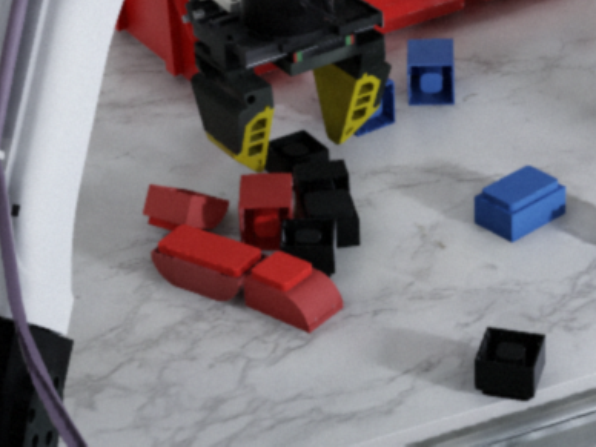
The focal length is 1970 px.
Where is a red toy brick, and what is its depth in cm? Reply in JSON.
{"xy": [312, 289], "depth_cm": 111.8}
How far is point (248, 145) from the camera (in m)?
1.21
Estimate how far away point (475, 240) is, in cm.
118.3
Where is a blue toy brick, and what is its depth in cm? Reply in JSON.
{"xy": [432, 59], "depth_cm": 133.2}
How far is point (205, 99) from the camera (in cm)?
122.1
